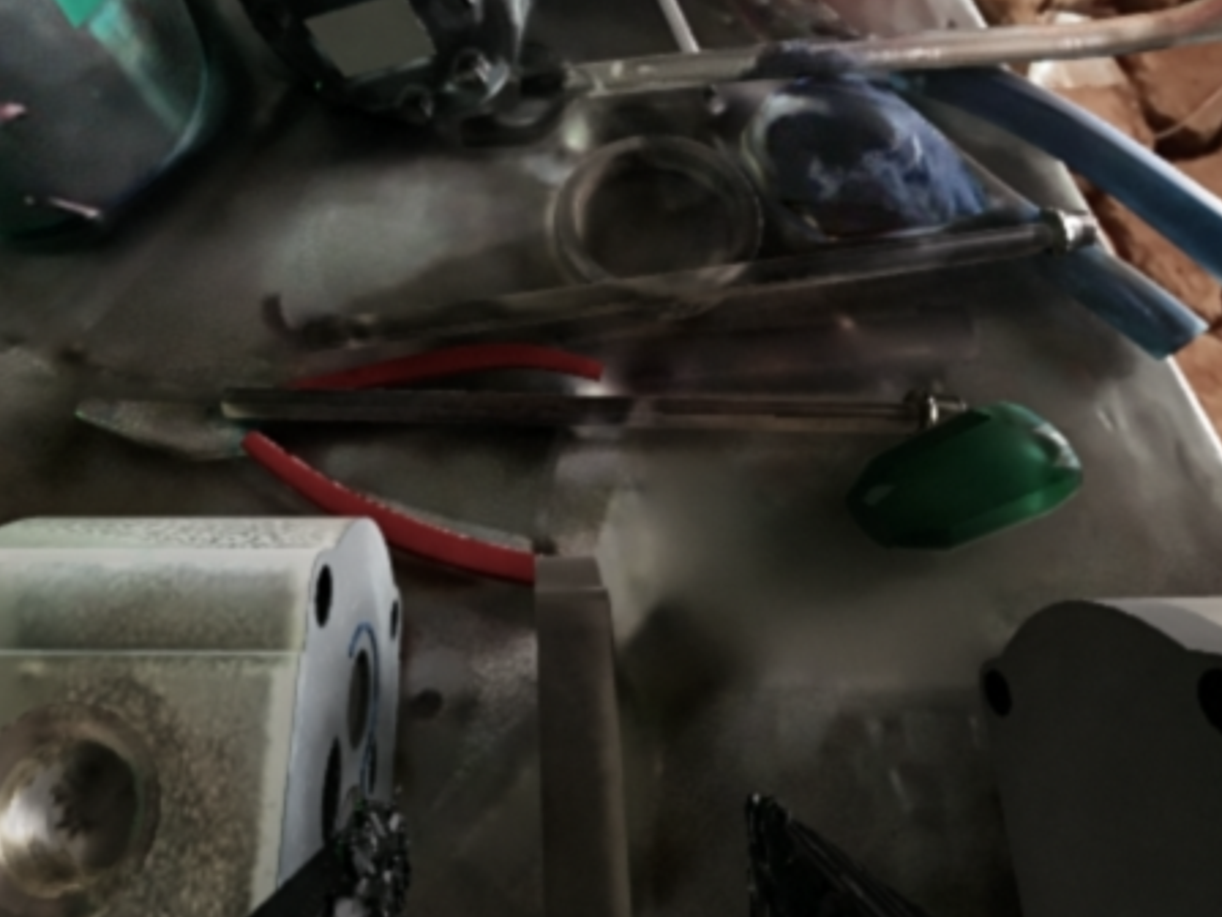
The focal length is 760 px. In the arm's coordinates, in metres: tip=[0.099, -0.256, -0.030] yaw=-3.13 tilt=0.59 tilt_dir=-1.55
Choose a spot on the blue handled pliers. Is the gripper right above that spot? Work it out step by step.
Blue handled pliers: at (1119, 167)
Spot straight below the gripper: (568, 828)
Error right in the picture ~ 0.170 m
Error up in the picture ~ 0.166 m
Picture right, in the arm's axes = (cos(yaw), sin(yaw)) = (cos(-3.13), sin(-3.13)) = (-1.000, -0.012)
Picture up, in the arm's axes = (-sin(yaw), cos(yaw)) = (0.012, -1.000)
Move = error right * picture right + error up * picture up = 0.170 * (-1.000, -0.012) + 0.166 * (0.012, -1.000) = (-0.168, -0.168) m
Goal = tip + move = (0.099, -0.256) + (-0.168, -0.168) = (-0.069, -0.424) m
Distance to move = sqrt((-0.168)**2 + (-0.168)**2) = 0.238 m
Lined up (within 0.02 m)? 0.238 >= 0.02, so no
